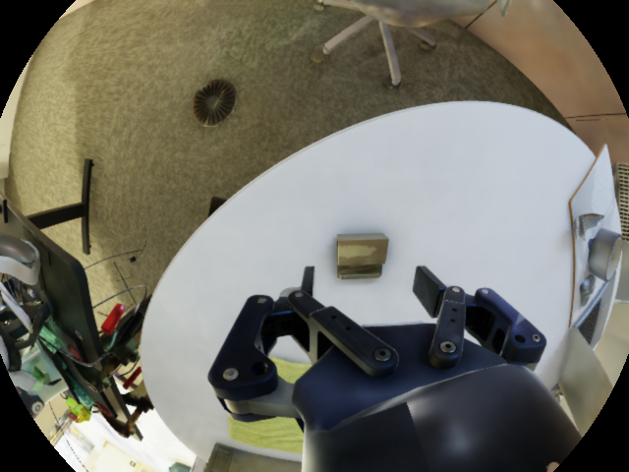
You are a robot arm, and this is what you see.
Estimate the camera's range to the spot at pixel (441, 37).
Options: 67.8 centimetres | 103.5 centimetres | 44.4 centimetres | 157.9 centimetres
=> 67.8 centimetres
Is the white slab at (575, 215) out past 8 centimetres from the camera?
Options: No | Yes
=> Yes
From this vantage point, how far off is the spot at pixel (289, 47)?
Options: 401.2 centimetres | 129.9 centimetres | 228.3 centimetres | 73.9 centimetres
=> 73.9 centimetres
Which one is closer up, the chair at (375, 10) or the metal block at (371, 258)?
Options: the metal block | the chair
=> the metal block
Of the spot at pixel (215, 173) and the spot at pixel (343, 37), is the latter farther from the camera?
Options: Yes | No
=> No
Camera-wise, the spot at pixel (487, 264) or the spot at pixel (448, 441), which is closer?
Options: the spot at pixel (448, 441) | the spot at pixel (487, 264)
=> the spot at pixel (448, 441)
Depth of the spot at pixel (556, 224) from the viewer?
Options: 39.3 centimetres | 19.2 centimetres
=> 19.2 centimetres
What is the distance between the metal block at (371, 258) and the chair at (375, 10), measured point to point?
Options: 32.6 centimetres | 19.5 centimetres | 54.2 centimetres
=> 54.2 centimetres
